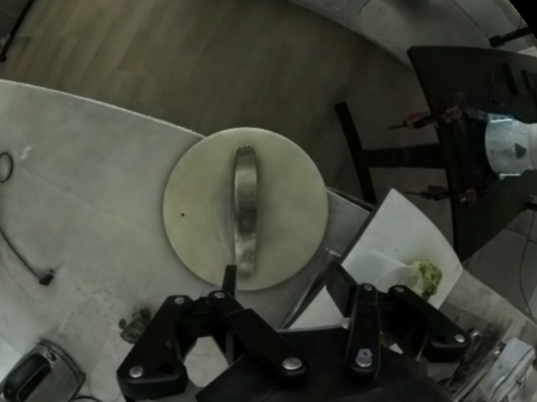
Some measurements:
In a straight line, how far is the spot at pixel (58, 155) from the fingertips? (Unit: cm) Digits only. 34.5
Q: how far are the fingertips from the black cable at (46, 277)? (Unit: cm) Digits only. 39.5
Give the straight-line distance between the round pot lid at (265, 210) and the tool tip. (Unit: cm) Digits only. 12.4
How far laterally do the gripper fingers have to travel to be aligned with the spot at pixel (52, 304)? (Unit: cm) left: 37.4
